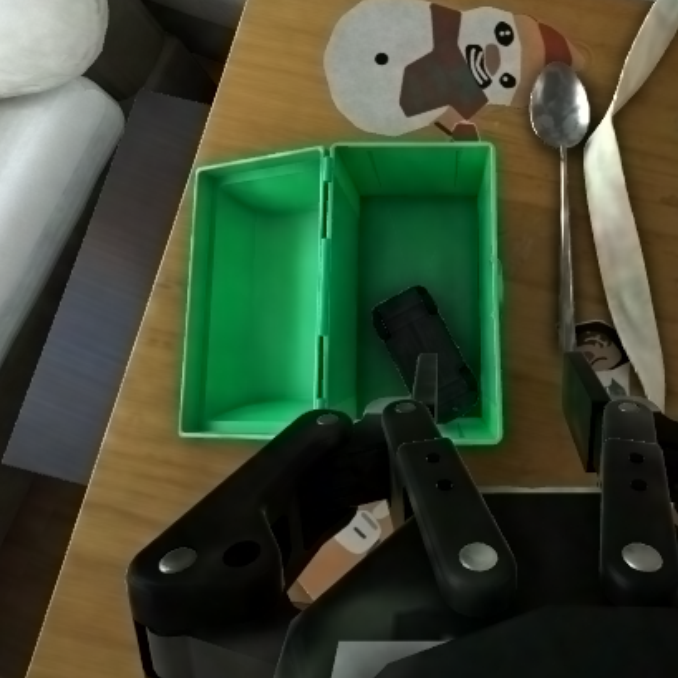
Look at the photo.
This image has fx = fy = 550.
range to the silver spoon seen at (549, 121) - 29.4 cm.
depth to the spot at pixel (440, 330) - 27.2 cm.
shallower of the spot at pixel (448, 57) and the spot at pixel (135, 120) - The spot at pixel (448, 57).
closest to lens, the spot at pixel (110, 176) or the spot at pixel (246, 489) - The spot at pixel (246, 489).
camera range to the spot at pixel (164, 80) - 113.3 cm.
